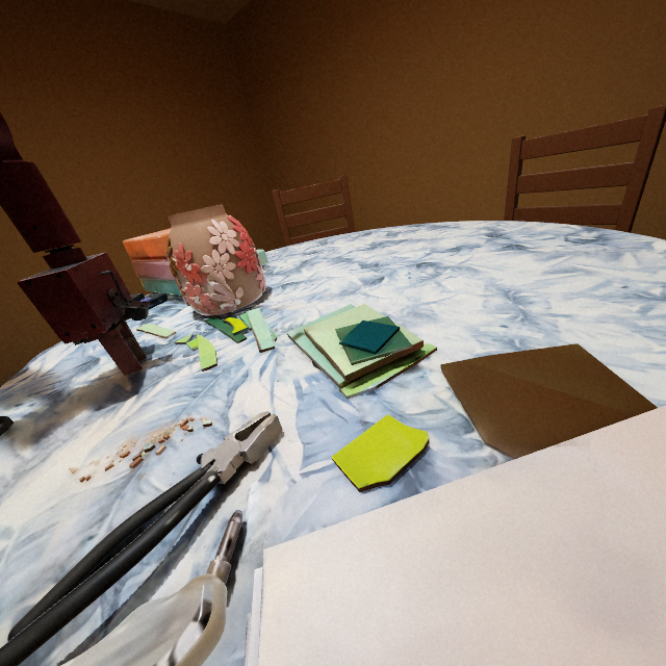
Seen from the camera, the black handled silver pliers near (210, 469) lie at a depth of 0.207 meters.
Of the green long curved strip near (205, 356) and the large pale green tile near (328, 346), the lower depth value goes to the large pale green tile.
Seen from the camera, of the round flowered container near (198, 240) and the dark teal square tile near (366, 330) the further one is the round flowered container.
Looking at the yellow-green tile near (386, 440) and the surface at (170, 451), the one further back is the surface at (170, 451).
Comparing how far the surface at (73, 377) and the surface at (205, 595) are from the camera, the nearer is the surface at (205, 595).
The estimated depth of the surface at (559, 511) from the camera is 0.148 meters.
The depth at the surface at (398, 470) is 0.194 meters.
